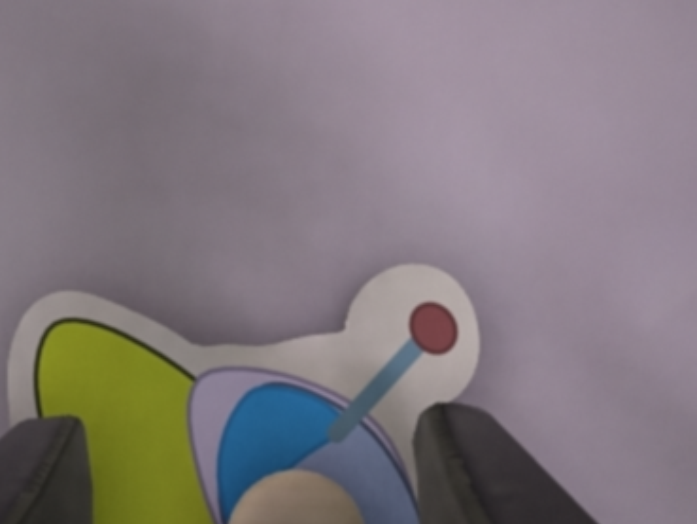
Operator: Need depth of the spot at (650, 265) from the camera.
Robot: That's 12.1 centimeters.
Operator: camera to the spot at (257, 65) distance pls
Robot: It's roughly 12.2 centimeters from the lens.
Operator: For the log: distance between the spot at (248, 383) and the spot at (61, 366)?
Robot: I get 1.9 centimeters.
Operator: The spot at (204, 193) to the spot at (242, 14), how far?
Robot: Roughly 2.1 centimeters in a straight line.
